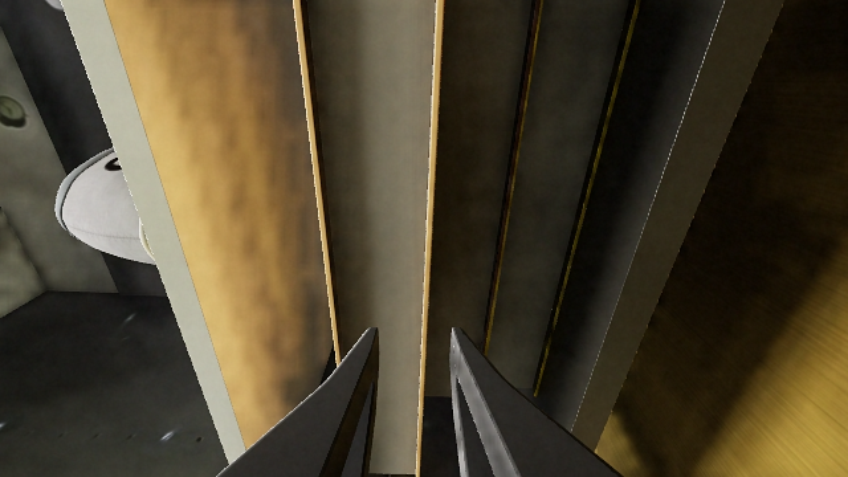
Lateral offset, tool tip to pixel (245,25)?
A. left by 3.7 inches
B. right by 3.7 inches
A
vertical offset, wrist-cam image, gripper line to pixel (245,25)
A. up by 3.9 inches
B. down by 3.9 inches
A
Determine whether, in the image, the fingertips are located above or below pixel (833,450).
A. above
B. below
A
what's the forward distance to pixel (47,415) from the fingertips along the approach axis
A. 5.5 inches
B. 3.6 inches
A
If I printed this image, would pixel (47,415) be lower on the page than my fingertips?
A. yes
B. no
A
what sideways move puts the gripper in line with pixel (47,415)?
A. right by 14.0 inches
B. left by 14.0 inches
B
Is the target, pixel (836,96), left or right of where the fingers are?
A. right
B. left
A
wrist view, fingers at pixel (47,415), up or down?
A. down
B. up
A
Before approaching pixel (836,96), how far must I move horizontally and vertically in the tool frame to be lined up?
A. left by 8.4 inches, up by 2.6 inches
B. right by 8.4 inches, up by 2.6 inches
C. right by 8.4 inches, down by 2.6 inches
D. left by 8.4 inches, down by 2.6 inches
B
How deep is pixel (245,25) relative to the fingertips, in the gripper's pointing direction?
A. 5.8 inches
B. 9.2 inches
A
